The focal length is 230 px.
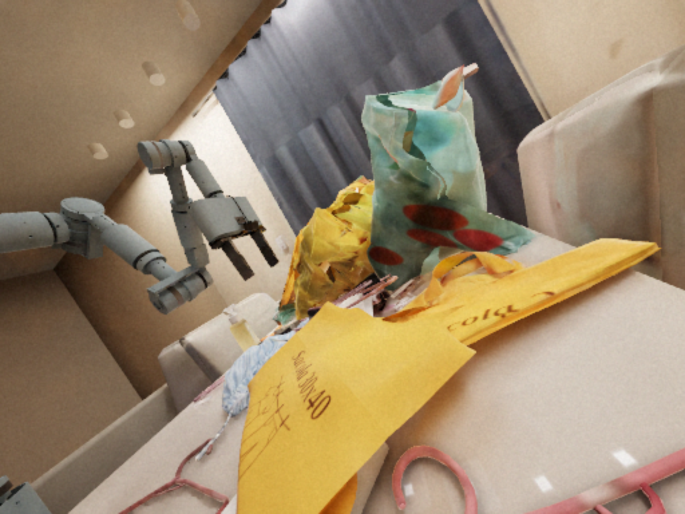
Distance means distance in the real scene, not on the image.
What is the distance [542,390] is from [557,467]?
0.05 metres

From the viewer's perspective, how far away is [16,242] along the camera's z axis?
21.96 inches

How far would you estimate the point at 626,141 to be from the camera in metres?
0.33

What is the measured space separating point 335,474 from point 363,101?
1.76m

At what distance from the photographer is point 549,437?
0.14 meters

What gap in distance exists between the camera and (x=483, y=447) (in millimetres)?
159

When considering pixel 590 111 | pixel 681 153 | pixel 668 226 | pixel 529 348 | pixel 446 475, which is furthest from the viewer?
pixel 590 111

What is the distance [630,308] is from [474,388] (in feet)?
0.48

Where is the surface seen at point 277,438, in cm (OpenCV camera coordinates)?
(-5.9, 16.4, 20.9)

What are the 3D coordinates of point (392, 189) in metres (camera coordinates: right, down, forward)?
(0.099, -0.133, 0.454)

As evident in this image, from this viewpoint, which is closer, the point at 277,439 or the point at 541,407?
the point at 541,407

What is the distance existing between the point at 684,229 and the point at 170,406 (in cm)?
172.5

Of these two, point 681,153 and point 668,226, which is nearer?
point 681,153

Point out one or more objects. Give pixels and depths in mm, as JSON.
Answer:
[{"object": "pink hanger", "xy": [582, 499], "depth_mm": 109}, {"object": "folded yellow bag", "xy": [527, 289], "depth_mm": 255}, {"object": "yellow shopping bag", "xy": [352, 356], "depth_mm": 242}, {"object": "teal printed bag", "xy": [438, 222], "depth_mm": 461}]

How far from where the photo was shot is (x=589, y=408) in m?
0.15

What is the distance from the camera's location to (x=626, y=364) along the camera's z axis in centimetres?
15.8

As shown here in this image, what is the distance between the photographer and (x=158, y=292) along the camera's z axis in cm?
56.4

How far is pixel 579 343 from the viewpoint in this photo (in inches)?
7.49
